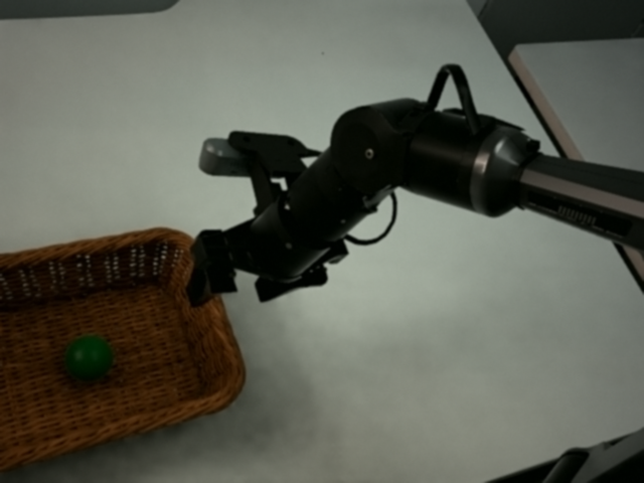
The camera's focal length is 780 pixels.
What's the z-distance of the green ball at column 88, row 350 from the camera? No need to be exact.

0.69 m.

the depth at the brown wicker basket at column 210, row 323? No need to be exact.

0.75 m.

The spot at pixel column 128, row 0: how much farther than the spot at pixel column 483, row 367? No need to be exact.

0.18 m.

Camera distance of the spot at pixel column 328, row 118? No need to be exact.

1.01 m.

